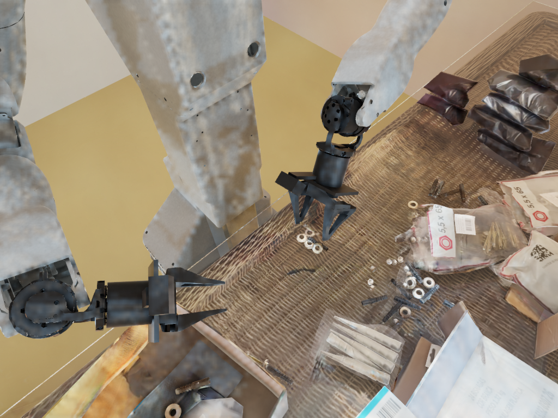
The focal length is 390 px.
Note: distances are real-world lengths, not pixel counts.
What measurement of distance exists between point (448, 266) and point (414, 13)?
49.2 centimetres

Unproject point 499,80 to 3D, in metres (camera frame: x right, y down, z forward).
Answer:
(0.537, -0.314, 0.941)

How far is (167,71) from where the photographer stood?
0.62 metres

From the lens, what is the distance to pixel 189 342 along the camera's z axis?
0.66 m

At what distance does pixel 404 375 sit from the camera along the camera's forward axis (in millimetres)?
693

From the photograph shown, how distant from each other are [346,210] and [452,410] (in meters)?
0.33

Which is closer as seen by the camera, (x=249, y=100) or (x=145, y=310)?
(x=145, y=310)

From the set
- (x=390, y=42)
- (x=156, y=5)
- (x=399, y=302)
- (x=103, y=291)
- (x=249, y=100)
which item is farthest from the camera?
(x=249, y=100)

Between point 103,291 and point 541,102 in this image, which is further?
point 541,102

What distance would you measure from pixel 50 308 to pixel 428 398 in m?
0.50

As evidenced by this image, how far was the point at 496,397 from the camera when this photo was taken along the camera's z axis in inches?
21.40

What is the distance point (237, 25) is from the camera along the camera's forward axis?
62.4 centimetres

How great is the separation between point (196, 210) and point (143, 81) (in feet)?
2.05

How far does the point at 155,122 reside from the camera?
873 mm

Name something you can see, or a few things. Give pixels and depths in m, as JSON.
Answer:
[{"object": "dark bag", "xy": [489, 114], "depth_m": 0.943}]

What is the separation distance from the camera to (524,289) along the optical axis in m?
0.74

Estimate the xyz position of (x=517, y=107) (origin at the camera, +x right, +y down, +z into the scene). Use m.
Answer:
(0.553, -0.235, 0.894)

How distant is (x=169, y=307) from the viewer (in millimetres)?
425
